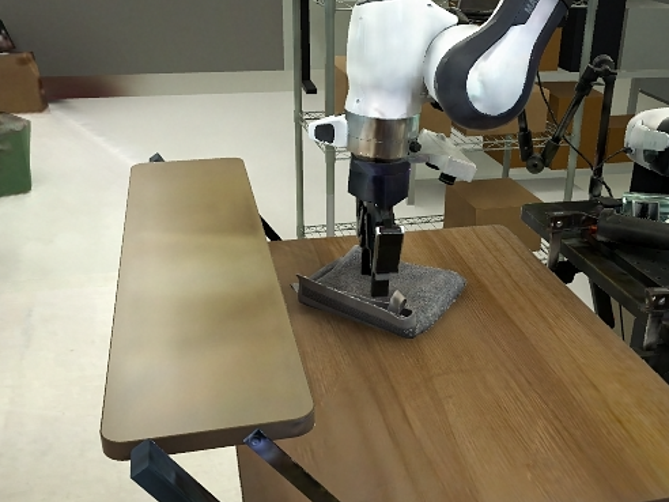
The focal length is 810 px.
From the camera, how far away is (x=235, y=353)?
65.0cm

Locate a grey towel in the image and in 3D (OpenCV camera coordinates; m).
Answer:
[396, 312], at (0.071, 0.070, 0.922)

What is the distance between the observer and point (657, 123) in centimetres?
119.5

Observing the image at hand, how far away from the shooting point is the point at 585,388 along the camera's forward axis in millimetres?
829

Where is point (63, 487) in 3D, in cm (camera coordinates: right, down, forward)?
(-58.1, 50.8, 176.7)

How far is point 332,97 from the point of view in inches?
86.15

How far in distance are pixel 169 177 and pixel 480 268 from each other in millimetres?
430

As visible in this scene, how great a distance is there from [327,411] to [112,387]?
251 mm

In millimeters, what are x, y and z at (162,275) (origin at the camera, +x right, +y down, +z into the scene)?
(-164, 24, 786)

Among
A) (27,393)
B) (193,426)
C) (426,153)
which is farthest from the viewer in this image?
(27,393)

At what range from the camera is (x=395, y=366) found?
0.872 meters

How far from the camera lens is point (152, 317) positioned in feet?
2.322

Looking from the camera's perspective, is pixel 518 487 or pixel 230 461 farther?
pixel 230 461

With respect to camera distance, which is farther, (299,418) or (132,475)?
(299,418)

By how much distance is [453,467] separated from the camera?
2.345 feet

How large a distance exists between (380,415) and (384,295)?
0.232m

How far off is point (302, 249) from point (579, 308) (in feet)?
1.302

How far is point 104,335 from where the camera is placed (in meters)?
2.379
